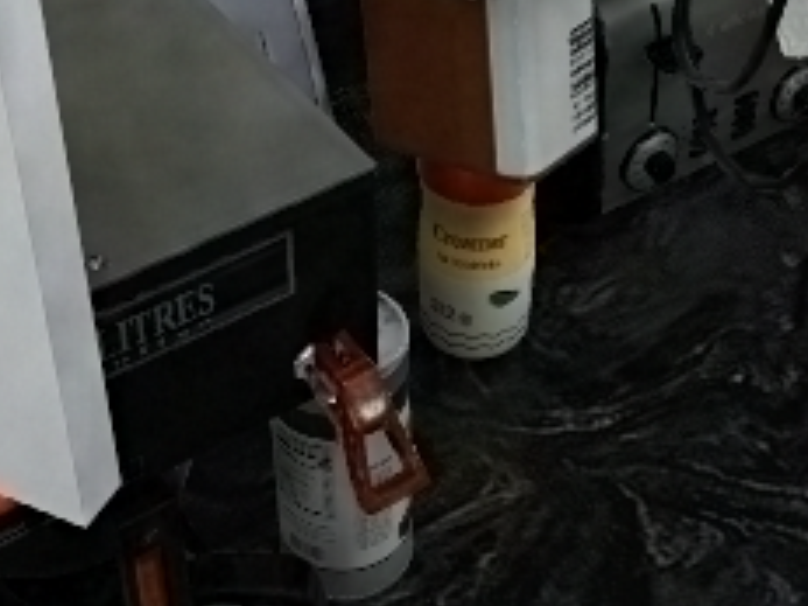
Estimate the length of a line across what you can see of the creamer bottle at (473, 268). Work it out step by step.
Real size ≈ 7.1 cm
Edges: (419, 267), (530, 270)
Size in the image = √((530 − 419)² + (270 − 267)²) = 111 px
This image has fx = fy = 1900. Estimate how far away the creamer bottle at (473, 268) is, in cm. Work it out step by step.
Depth = focal length × real size ÷ size in the image = 1900 × 7.1 ÷ 111 = 121.5 cm
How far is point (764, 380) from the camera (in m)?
1.25
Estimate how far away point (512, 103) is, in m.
0.81
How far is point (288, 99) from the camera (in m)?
0.73
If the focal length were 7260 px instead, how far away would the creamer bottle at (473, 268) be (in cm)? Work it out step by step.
Depth = focal length × real size ÷ size in the image = 7260 × 7.1 ÷ 111 = 464.4 cm
